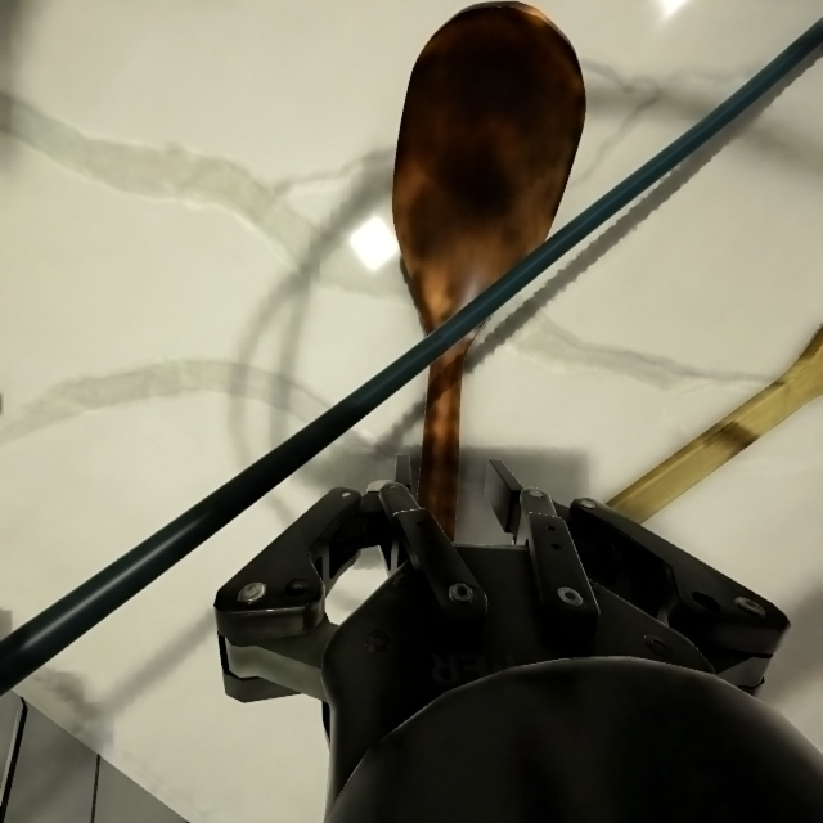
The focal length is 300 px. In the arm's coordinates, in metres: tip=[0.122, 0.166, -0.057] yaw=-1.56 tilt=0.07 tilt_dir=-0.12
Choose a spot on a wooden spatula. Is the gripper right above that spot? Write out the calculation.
Wooden spatula: pixel (754, 426)
Spot straight below the gripper: (445, 468)
Offset right in the picture: about 0.186 m
Offset up in the picture: about 0.035 m
Picture right, in the arm's axes = (cos(yaw), sin(yaw)) = (cos(-1.56), sin(-1.56)) = (0.011, -1.000)
Picture up, in the arm's axes = (-sin(yaw), cos(yaw)) = (1.000, 0.011)
Move = offset right * picture right + offset up * picture up = 0.186 * (0.011, -1.000) + 0.035 * (1.000, 0.011) = (0.037, -0.186) m
Target = tip + move = (0.122, 0.166) + (0.037, -0.186) = (0.159, -0.020) m
Distance to move = sqrt(0.037^2 + (-0.186)^2) = 0.190 m
Lined up (within 0.02 m)? 0.190 >= 0.02, so no
